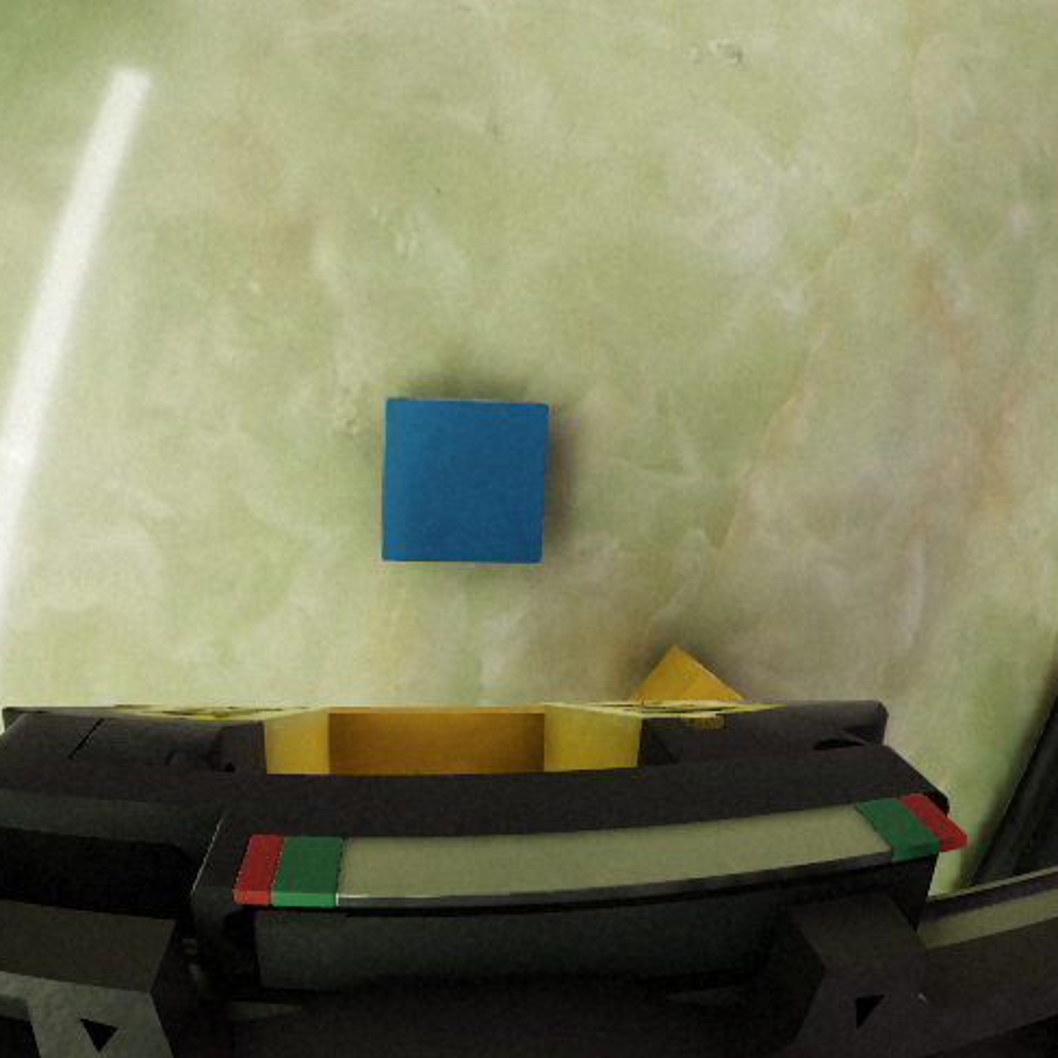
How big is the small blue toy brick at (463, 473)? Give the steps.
True size ≈ 3.2 cm
Edge pixels: (461, 561), (466, 399)
Size in pixels = √((466 - 461)² + (561 - 399)²) = 162 px
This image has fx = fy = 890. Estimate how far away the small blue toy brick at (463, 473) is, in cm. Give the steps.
Depth = focal length × true size / size in pixels = 890 × 3.2 / 162 = 17.6 cm
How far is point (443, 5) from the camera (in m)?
0.183
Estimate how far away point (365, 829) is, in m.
0.050
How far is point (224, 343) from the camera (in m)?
0.191
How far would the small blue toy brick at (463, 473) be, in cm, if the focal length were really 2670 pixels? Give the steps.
Depth = focal length × true size / size in pixels = 2670 × 3.2 / 162 = 52.7 cm
